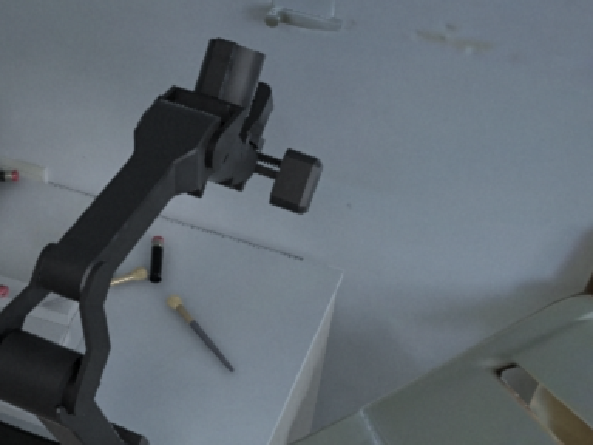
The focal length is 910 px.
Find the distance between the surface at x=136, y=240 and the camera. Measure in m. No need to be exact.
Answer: 0.74
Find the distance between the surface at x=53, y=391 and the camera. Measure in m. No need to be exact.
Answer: 0.65
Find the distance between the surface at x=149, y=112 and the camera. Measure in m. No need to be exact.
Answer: 0.80
